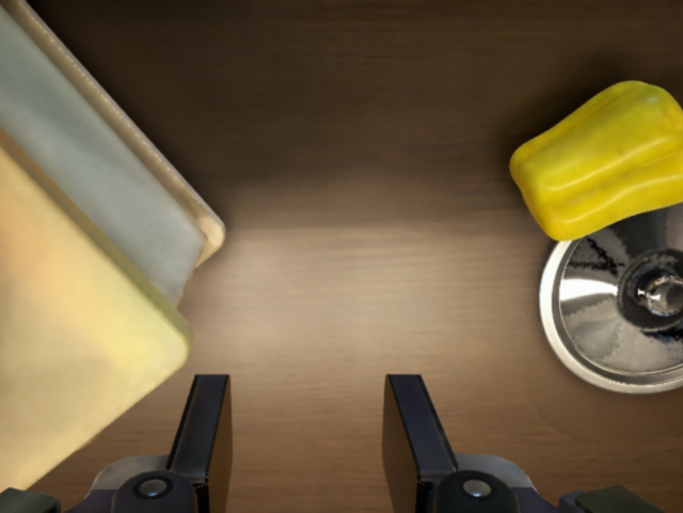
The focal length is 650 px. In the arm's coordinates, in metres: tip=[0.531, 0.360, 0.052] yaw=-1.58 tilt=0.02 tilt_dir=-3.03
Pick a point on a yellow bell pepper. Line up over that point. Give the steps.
Yellow bell pepper: at (638, 150)
Where the gripper would land: (300, 246)
Offset right in the picture: about 0.113 m
Offset up in the picture: about 0.046 m
Picture right, in the arm's axes = (cos(yaw), sin(yaw)) = (cos(-1.58), sin(-1.58)) = (-0.009, -1.000)
Picture up, in the arm's axes = (-sin(yaw), cos(yaw)) = (1.000, -0.009)
Move = offset right * picture right + offset up * picture up = 0.113 * (-0.009, -1.000) + 0.046 * (1.000, -0.009) = (0.045, -0.113) m
Target = tip + move = (0.531, 0.360) + (0.045, -0.113) = (0.576, 0.247) m
Distance to move = sqrt(0.045^2 + (-0.113)^2) = 0.122 m
Lined up to begin with (within 0.02 m)? 0.122 >= 0.02, so no
